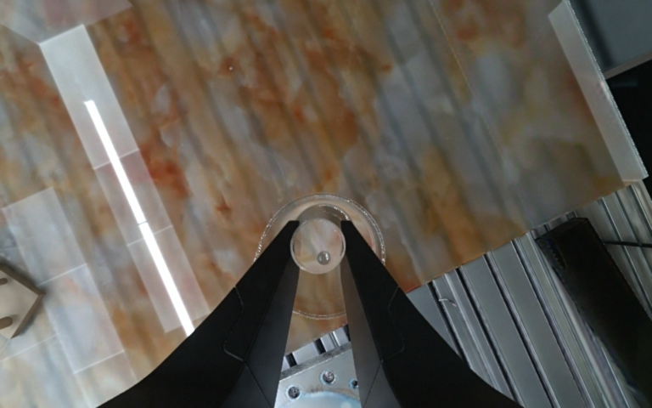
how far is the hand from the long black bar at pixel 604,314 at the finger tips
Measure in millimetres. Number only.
393
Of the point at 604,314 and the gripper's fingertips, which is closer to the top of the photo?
the gripper's fingertips
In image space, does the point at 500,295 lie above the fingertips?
no
